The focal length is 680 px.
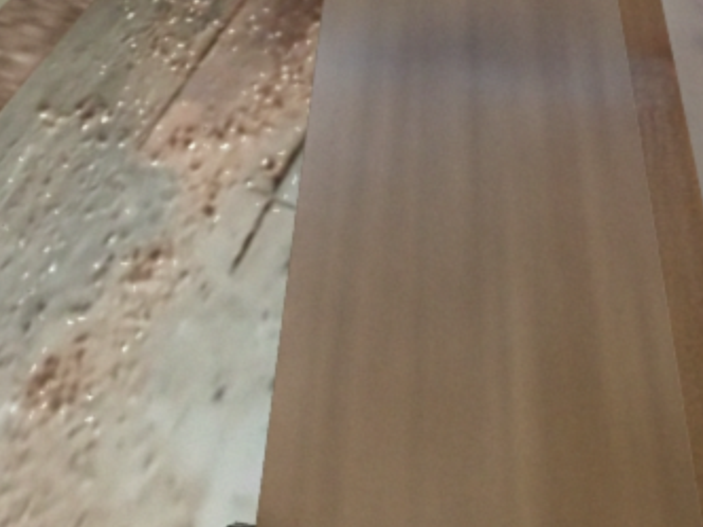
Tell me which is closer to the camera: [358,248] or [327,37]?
[358,248]

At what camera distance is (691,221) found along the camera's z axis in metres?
0.11

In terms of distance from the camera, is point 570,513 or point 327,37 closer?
point 570,513

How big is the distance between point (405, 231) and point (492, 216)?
1.7 cm

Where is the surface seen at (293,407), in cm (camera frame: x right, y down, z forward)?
(-0.9, 2.5, 12.6)

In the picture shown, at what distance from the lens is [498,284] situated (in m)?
0.12

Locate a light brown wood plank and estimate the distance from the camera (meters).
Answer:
(462, 439), 0.114 meters

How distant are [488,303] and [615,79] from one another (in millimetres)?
55

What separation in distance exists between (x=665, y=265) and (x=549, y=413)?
0.109ft

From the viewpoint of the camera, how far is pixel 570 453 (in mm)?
107

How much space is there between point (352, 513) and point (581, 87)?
3.60 inches

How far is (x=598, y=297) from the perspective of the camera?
11.5 centimetres

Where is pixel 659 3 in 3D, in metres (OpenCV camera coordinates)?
(0.068, -0.057, 0.135)

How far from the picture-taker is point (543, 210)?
125 millimetres

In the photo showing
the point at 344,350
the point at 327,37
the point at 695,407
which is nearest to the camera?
the point at 695,407

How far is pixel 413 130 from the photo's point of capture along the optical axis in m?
0.14

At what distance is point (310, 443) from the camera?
4.81 inches

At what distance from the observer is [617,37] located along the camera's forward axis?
0.14 m
